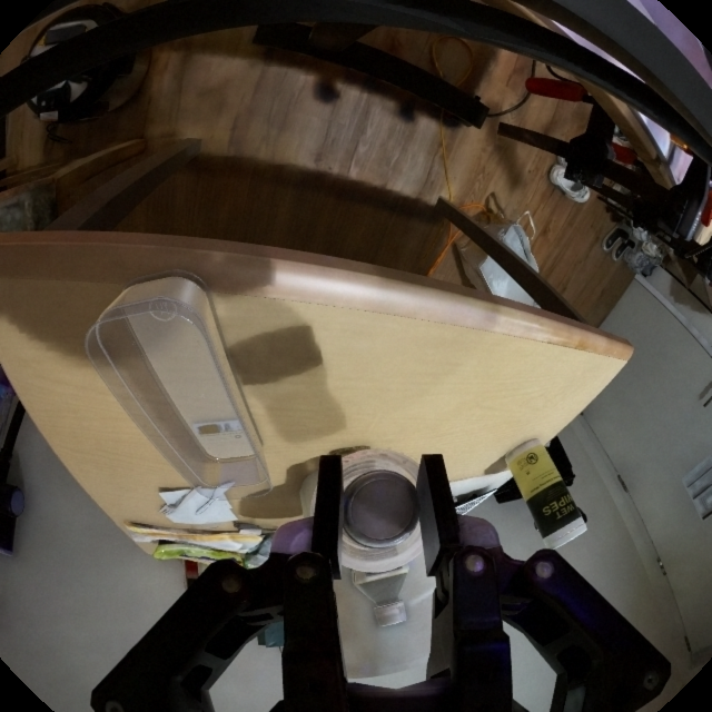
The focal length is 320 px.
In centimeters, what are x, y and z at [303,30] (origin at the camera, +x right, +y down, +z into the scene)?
(-12.1, -74.7, 46.0)

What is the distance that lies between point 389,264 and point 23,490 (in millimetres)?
1520

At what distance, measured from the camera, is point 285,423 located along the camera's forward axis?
1.054 feet

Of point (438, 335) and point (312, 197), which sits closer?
point (438, 335)

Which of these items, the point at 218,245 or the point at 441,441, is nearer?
the point at 218,245

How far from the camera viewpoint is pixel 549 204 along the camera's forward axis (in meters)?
1.024

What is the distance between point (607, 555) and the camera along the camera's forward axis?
111.7 centimetres

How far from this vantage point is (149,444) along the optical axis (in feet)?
0.983

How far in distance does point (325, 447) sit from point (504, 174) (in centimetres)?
107.2

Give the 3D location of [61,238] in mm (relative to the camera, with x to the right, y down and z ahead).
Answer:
(-206, -82, 147)

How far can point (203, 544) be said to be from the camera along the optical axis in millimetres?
541

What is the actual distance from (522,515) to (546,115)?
1632 mm

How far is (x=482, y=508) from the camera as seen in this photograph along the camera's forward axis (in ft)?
3.883

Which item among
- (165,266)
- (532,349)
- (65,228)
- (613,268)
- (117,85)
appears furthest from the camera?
(613,268)

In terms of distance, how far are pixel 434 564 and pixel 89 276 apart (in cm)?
24.8

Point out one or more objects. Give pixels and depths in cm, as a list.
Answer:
- clear plastic case [146,373]: 21.4 cm
- wooden chair [108,159]: 45.5 cm

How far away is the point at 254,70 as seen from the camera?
0.562m

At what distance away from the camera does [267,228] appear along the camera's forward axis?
90.4 centimetres
